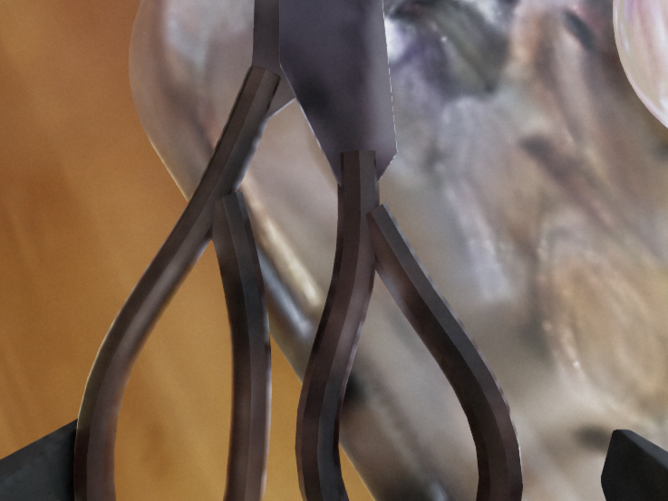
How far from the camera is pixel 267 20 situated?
99mm

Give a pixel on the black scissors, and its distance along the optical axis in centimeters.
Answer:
(345, 72), 9.5 centimeters

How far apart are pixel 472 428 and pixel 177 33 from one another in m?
0.094

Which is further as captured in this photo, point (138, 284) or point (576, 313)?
point (576, 313)

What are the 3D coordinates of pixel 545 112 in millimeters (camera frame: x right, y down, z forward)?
(61, -40, 148)

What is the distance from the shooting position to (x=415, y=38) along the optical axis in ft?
0.503

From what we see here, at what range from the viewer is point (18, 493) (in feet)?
0.267

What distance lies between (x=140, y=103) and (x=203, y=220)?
0.031 meters

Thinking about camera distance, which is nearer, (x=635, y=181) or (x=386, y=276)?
(x=386, y=276)

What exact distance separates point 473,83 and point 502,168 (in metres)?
0.027

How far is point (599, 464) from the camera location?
0.463 ft

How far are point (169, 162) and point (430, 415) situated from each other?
0.075m

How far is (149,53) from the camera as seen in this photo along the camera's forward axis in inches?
4.19

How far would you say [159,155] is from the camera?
10.6 cm

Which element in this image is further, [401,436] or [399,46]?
[399,46]

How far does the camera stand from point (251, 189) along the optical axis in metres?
0.105

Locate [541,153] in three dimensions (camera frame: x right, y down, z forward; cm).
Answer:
(5.9, -2.8, 14.8)

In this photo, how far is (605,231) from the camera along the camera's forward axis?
0.475 ft
